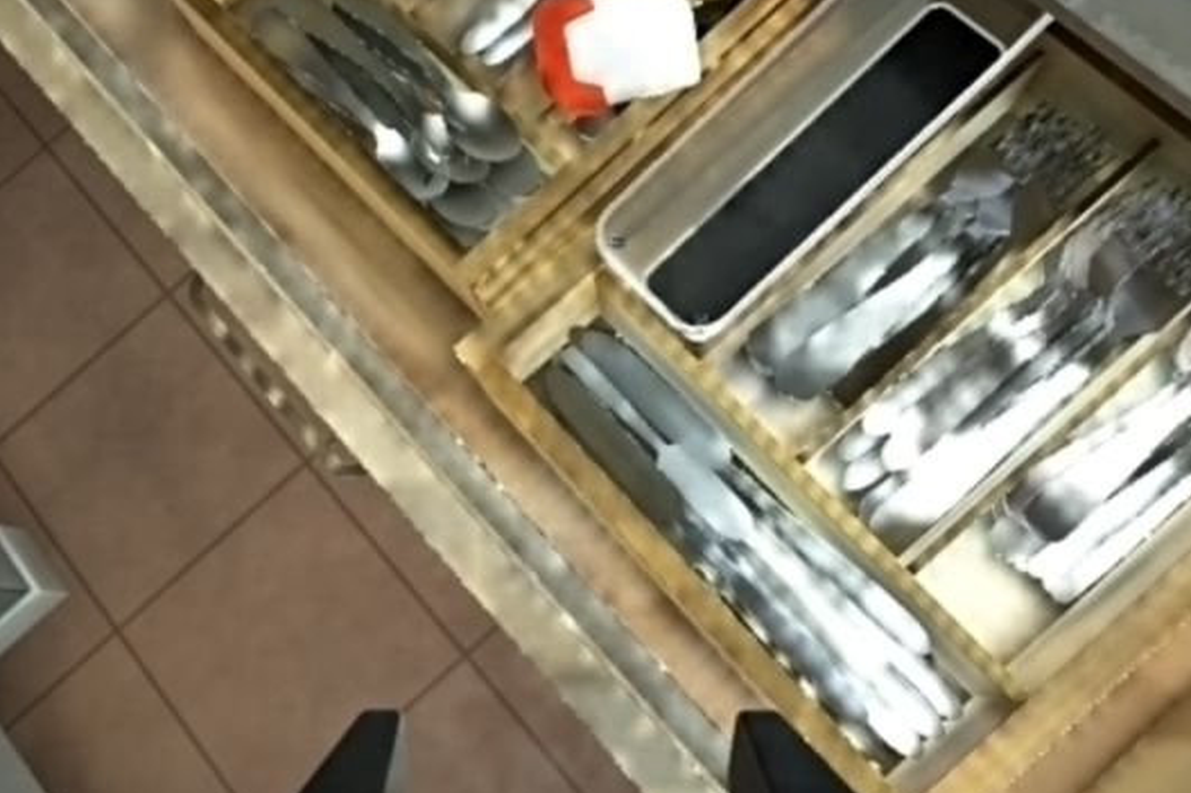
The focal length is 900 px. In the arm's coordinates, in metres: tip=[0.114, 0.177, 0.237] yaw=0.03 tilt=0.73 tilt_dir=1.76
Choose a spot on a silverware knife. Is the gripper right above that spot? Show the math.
Silverware knife: at (633, 468)
Where the gripper would land: (631, 669)
Offset right in the image ≈ 0.002 m
Offset up in the image ≈ 0.092 m
Image right, in the arm's axes = (cos(yaw), sin(yaw)) = (cos(0.03), sin(0.03)) = (1.000, 0.030)
Image up, in the arm's axes = (-sin(yaw), cos(yaw)) = (-0.030, 1.000)
Move = offset right * image right + offset up * image up = 0.002 * (1.000, 0.030) + 0.092 * (-0.030, 1.000) = (-0.001, 0.092) m
New position = tip + move = (0.114, 0.177) + (-0.001, 0.092) = (0.113, 0.269) m
Length of the move = sqrt((-0.001)^2 + 0.092^2) = 0.092 m
Lined up (within 0.02 m)? 0.092 >= 0.02, so no
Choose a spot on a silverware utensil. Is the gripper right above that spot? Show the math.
Silverware utensil: at (823, 367)
Where the gripper would land: (631, 669)
Offset right in the image ≈ 0.094 m
Offset up in the image ≈ 0.140 m
Image right, in the arm's axes = (cos(yaw), sin(yaw)) = (cos(0.03), sin(0.03)) = (1.000, 0.030)
Image up, in the arm's axes = (-sin(yaw), cos(yaw)) = (-0.030, 1.000)
Move = offset right * image right + offset up * image up = 0.094 * (1.000, 0.030) + 0.140 * (-0.030, 1.000) = (0.090, 0.143) m
New position = tip + move = (0.114, 0.177) + (0.090, 0.143) = (0.204, 0.320) m
Length of the move = sqrt(0.090^2 + 0.143^2) = 0.169 m
Lined up (within 0.02 m)? 0.169 >= 0.02, so no
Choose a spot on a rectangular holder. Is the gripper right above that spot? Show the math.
Rectangular holder: at (839, 84)
Where the gripper would land: (631, 669)
Offset right in the image ≈ 0.108 m
Offset up in the image ≈ 0.279 m
Image right, in the arm's axes = (cos(yaw), sin(yaw)) = (cos(0.03), sin(0.03)) = (1.000, 0.030)
Image up, in the arm's axes = (-sin(yaw), cos(yaw)) = (-0.030, 1.000)
Move = offset right * image right + offset up * image up = 0.108 * (1.000, 0.030) + 0.279 * (-0.030, 1.000) = (0.100, 0.282) m
New position = tip + move = (0.114, 0.177) + (0.100, 0.282) = (0.214, 0.459) m
Length of the move = sqrt(0.100^2 + 0.282^2) = 0.299 m
Lined up (within 0.02 m)? 0.299 >= 0.02, so no
